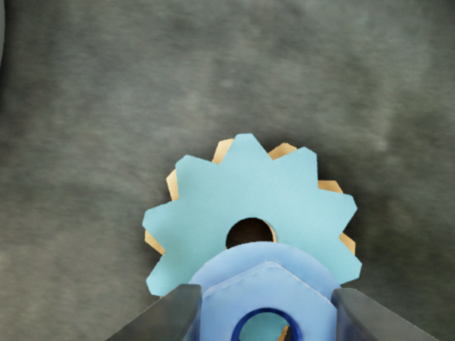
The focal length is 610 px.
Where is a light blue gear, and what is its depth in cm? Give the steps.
Location: (260, 182)
Opposite edges: (143, 219), (355, 204)
Span in the image = √((355 − 143)² + (219 − 204)²) = 213 px
Real span ≈ 5.1 cm
Depth = focal length × real span / span in the image = 610 × 5.1 / 213 = 14.6 cm
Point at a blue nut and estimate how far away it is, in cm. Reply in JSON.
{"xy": [236, 278], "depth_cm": 10.9}
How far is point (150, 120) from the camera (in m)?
0.16
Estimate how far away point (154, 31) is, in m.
0.17
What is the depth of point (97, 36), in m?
0.16
